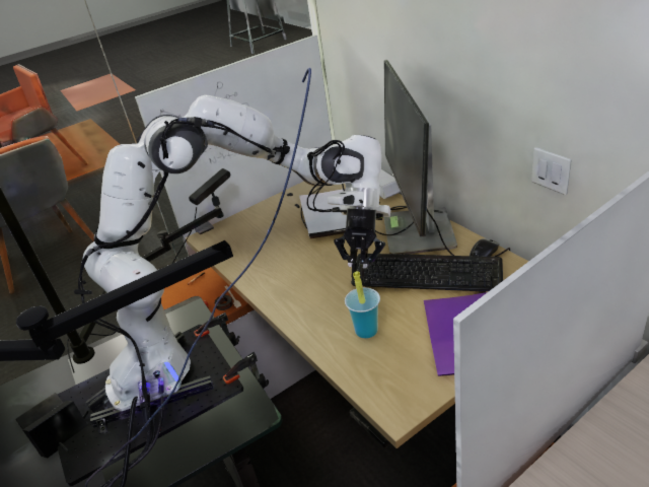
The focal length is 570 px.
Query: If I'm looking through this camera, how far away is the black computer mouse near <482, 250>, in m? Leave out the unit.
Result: 1.78
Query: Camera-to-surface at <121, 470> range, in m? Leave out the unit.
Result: 1.34
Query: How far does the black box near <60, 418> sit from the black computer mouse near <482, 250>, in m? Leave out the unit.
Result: 1.26
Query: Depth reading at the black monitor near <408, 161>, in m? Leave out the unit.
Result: 1.69
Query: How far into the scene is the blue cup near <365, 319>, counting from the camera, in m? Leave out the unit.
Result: 1.53
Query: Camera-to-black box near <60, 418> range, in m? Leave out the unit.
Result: 1.39
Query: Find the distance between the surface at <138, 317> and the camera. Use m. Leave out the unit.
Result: 1.33
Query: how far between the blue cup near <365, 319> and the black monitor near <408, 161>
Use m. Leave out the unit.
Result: 0.49
